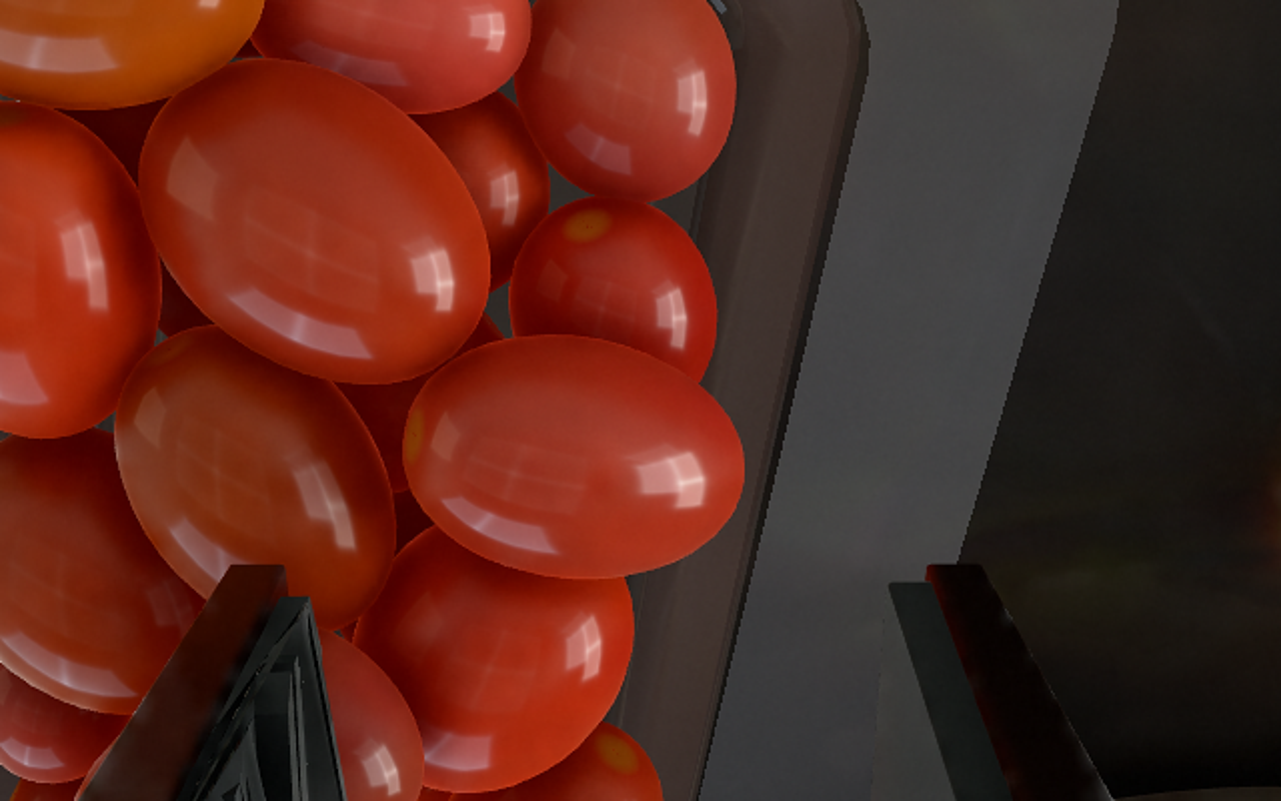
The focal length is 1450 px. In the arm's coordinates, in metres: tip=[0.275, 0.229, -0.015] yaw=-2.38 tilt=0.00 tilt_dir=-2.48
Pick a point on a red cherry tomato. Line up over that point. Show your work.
Red cherry tomato: at (391, 229)
Where the gripper would land: (612, 535)
Error right in the image ≈ -0.018 m
Error up in the image ≈ 0.026 m
Image right, in the arm's axes = (cos(yaw), sin(yaw)) = (cos(-2.38), sin(-2.38)) = (-0.724, -0.690)
Image up, in the arm's axes = (-sin(yaw), cos(yaw)) = (0.690, -0.724)
Move = error right · image right + error up · image up = -0.018 · (-0.724, -0.690) + 0.026 · (0.690, -0.724) = (0.031, -0.006) m
Target = tip + move = (0.275, 0.229) + (0.031, -0.006) = (0.306, 0.223) m
Length of the move = √(0.031² + (-0.006)²) = 0.032 m
Lined up before the move (within 0.02 m)? 0.032 ≥ 0.02, so no
